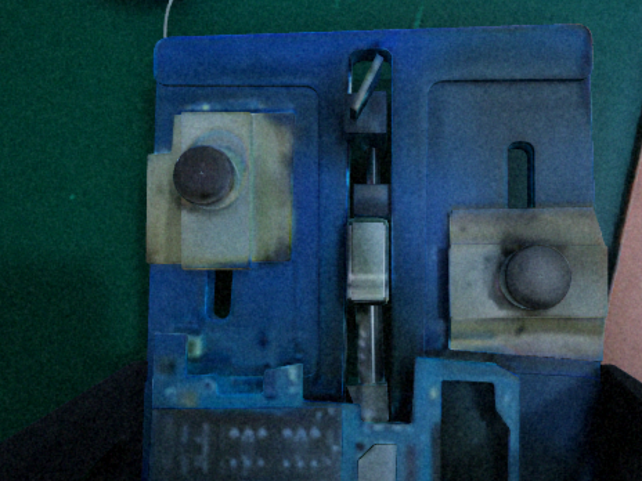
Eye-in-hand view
estimated depth of the blue board holder at (240, 134) = 11 cm
camera depth of pixel (288, 64) = 11 cm
line length the blue board holder at (240, 134) to pixel (489, 476) = 8 cm
pixel (567, 223) camera range = 10 cm
pixel (219, 73) depth = 11 cm
pixel (367, 358) observed depth = 10 cm
line length pixel (567, 223) to pixel (395, 246) = 3 cm
depth to pixel (489, 476) = 10 cm
